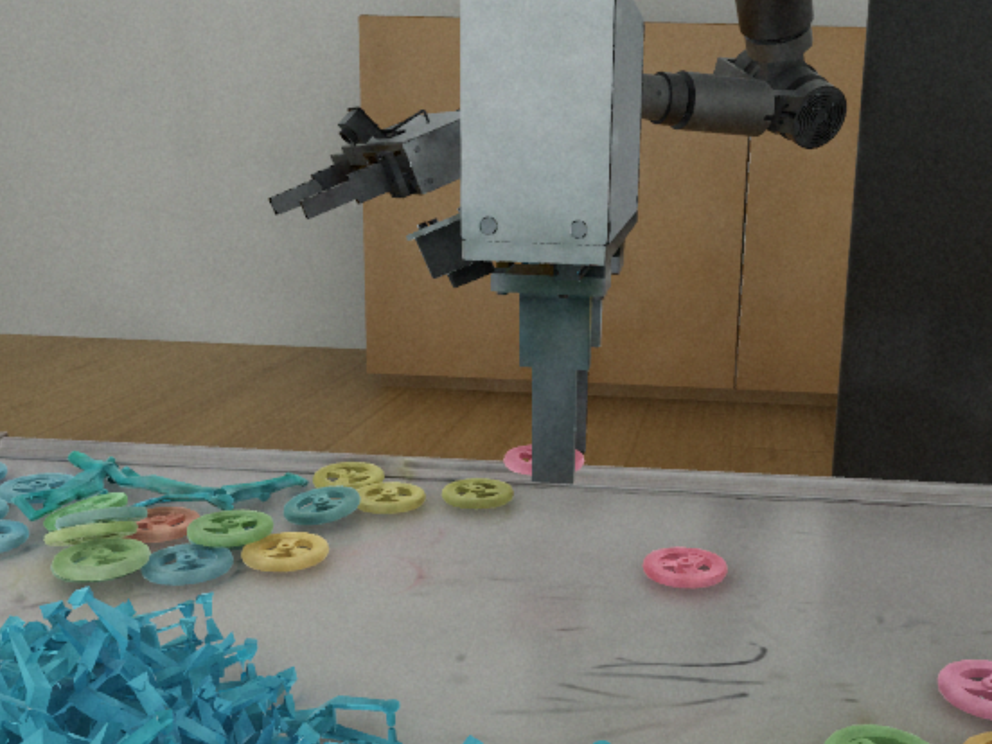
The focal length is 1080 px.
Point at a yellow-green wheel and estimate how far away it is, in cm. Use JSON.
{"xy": [489, 489], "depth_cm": 46.4}
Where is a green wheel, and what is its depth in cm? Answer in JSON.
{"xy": [87, 568], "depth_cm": 35.9}
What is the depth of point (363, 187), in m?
0.88
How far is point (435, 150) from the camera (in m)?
0.88
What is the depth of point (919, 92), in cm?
70.9
